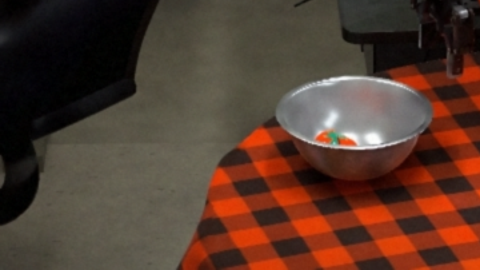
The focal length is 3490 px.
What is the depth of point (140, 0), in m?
5.05
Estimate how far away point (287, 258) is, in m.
4.23
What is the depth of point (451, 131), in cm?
453.8
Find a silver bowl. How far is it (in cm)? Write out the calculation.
Location: (327, 103)
Endpoints: (284, 128), (425, 128)
Size in the image = 425 - 284 = 141 px
Real size ≈ 17.7 cm
Depth = focal length · real size / size in the image = 3490 · 17.7 / 141 = 438.1 cm
